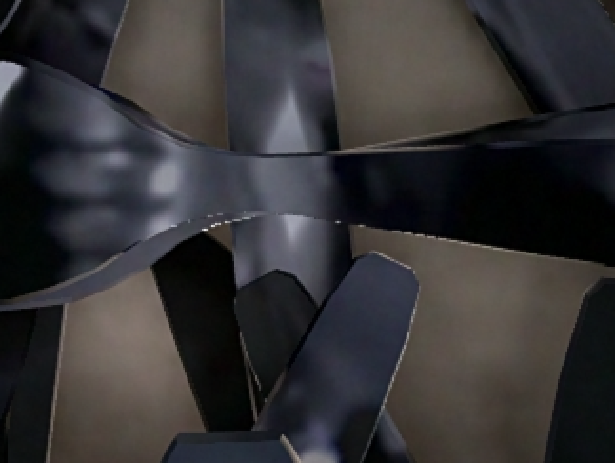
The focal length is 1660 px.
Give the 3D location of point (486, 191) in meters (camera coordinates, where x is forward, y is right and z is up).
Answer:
(0.170, 0.018, 0.004)

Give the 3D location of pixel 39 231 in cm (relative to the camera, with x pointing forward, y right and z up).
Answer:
(16.4, -2.7, 0.0)

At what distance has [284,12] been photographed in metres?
0.189

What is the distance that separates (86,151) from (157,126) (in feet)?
0.045

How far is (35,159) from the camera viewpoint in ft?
0.534

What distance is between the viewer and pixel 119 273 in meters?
0.180

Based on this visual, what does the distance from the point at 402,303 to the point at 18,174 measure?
0.158 feet

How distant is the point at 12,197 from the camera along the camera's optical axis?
16.3 cm

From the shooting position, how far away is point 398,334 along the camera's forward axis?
0.613 feet

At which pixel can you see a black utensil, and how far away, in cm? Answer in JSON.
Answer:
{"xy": [612, 427], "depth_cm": 17.4}

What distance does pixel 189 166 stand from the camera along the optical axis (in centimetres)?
16.7

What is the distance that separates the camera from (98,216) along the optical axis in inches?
6.51

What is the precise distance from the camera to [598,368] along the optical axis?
0.173 metres
